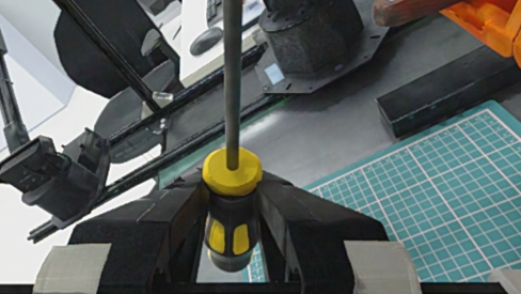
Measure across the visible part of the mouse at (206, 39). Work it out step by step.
Actual size ≈ 9.1 cm
Edges: (192, 55), (219, 27)
Size in pixels = √((219 - 192)² + (55 - 27)²) = 39 px
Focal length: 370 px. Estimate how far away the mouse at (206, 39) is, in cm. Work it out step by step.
Distance = focal length × actual size / size in pixels = 370 × 9.1 / 39 = 86.3 cm
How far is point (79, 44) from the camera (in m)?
1.622
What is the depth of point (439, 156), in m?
0.356
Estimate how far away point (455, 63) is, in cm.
38.8
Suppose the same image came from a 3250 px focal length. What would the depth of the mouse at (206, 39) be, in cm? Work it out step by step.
Distance = focal length × actual size / size in pixels = 3250 × 9.1 / 39 = 758.3 cm
